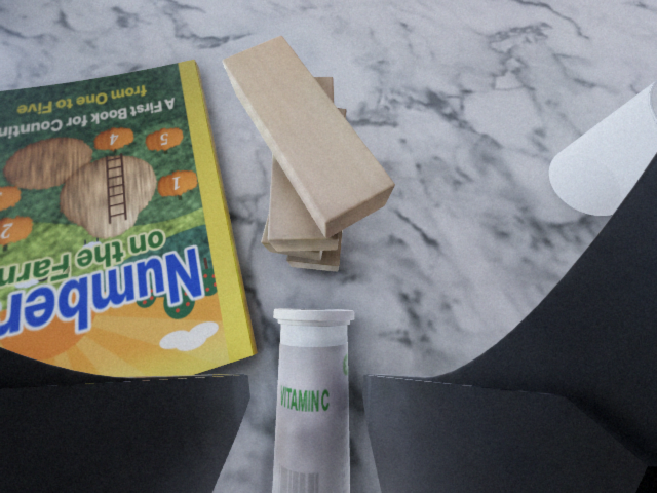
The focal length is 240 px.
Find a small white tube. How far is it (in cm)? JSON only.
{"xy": [322, 465], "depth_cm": 7.8}
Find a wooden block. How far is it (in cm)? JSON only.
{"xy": [314, 136], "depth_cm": 7.7}
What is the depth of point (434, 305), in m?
0.12
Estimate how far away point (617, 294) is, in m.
0.01
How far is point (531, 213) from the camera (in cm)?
13.5
